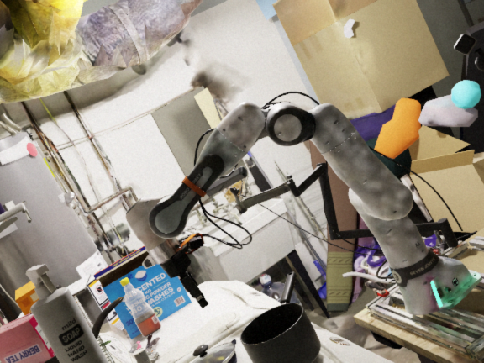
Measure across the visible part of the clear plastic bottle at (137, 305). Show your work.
True size ≈ 24.4 cm
Edge pixels: (122, 279), (153, 332)
Apparent size = √((153 − 122)² + (332 − 279)²) = 61 px
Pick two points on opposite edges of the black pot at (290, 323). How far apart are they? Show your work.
True size ≈ 19.4 cm
Edge pixels: (240, 339), (307, 315)
Apparent size = √((307 − 240)² + (339 − 315)²) = 71 px
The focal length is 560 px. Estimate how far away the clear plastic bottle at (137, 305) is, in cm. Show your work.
Distance = focal length × true size / apparent size = 560 × 24.4 / 61 = 224.0 cm
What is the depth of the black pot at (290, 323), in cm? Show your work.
Distance = focal length × true size / apparent size = 560 × 19.4 / 71 = 153.0 cm
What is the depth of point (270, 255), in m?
3.48
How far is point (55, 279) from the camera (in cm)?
243.6
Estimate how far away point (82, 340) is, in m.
1.06
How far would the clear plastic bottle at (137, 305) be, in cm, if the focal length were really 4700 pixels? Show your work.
Distance = focal length × true size / apparent size = 4700 × 24.4 / 61 = 1880.0 cm
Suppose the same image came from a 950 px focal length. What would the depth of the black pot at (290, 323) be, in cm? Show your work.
Distance = focal length × true size / apparent size = 950 × 19.4 / 71 = 259.6 cm
